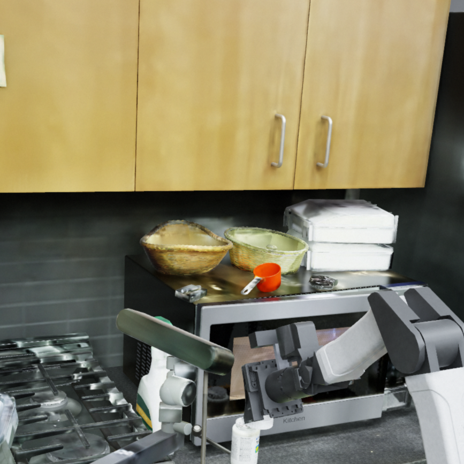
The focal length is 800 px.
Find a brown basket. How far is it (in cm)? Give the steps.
Position in the image: (191, 244)
Opposite edges: (143, 247), (232, 247)
Apparent size = 232 − 143 = 89 px
Real size ≈ 18.4 cm
Distance from the camera = focal length × real size / apparent size = 800 × 18.4 / 89 = 165.4 cm
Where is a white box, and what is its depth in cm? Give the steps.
Position in the image: (319, 214)
Opposite edges: (283, 219), (397, 222)
Apparent size = √((397 − 283)² + (222 − 219)²) = 114 px
Real size ≈ 28.0 cm
Distance from the camera = focal length × real size / apparent size = 800 × 28.0 / 114 = 196.5 cm
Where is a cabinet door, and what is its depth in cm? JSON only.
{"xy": [403, 22], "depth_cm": 165.2}
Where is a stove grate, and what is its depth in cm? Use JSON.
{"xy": [134, 422], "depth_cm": 150.4}
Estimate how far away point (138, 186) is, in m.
1.508
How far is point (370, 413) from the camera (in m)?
1.742
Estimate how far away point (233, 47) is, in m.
1.504
